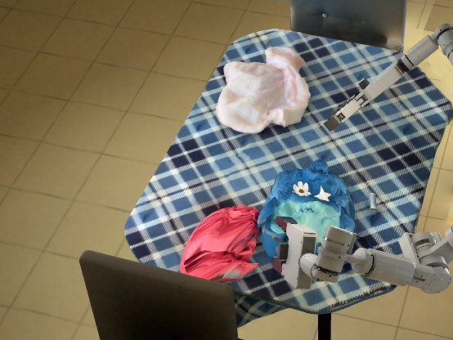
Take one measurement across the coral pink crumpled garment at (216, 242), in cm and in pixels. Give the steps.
True size ≈ 20.4 cm
Edges: (187, 241), (255, 244)
Apparent size = √((255 - 187)² + (244 - 241)²) = 68 px
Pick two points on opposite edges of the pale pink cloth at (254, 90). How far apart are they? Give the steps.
True size ≈ 29.6 cm
Edges: (219, 97), (306, 82)
Apparent size = √((306 - 219)² + (97 - 82)²) = 88 px
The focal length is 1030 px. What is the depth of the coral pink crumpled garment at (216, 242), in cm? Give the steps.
Depth = focal length · true size / apparent size = 1030 · 20.4 / 68 = 309.0 cm
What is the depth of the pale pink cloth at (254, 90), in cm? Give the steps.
Depth = focal length · true size / apparent size = 1030 · 29.6 / 88 = 346.5 cm
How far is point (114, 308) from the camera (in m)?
2.849
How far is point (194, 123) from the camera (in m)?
3.402
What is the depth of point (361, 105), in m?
3.132
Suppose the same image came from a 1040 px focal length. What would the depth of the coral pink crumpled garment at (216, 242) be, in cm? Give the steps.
Depth = focal length · true size / apparent size = 1040 · 20.4 / 68 = 312.0 cm
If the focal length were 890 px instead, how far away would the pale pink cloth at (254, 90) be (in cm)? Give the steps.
Depth = focal length · true size / apparent size = 890 · 29.6 / 88 = 299.4 cm
